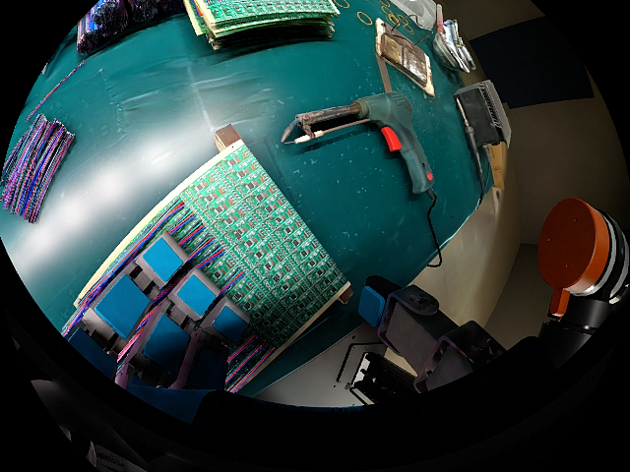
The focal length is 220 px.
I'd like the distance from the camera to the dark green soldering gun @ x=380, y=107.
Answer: Roughly 22.6 cm.
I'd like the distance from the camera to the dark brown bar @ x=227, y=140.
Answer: Roughly 15.6 cm.
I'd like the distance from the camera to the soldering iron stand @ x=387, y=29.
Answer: Roughly 25.8 cm.
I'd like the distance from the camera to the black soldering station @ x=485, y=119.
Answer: Roughly 35.2 cm.
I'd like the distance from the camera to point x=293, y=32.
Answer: Roughly 18.8 cm.
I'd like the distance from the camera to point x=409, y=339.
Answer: Roughly 9.7 cm.
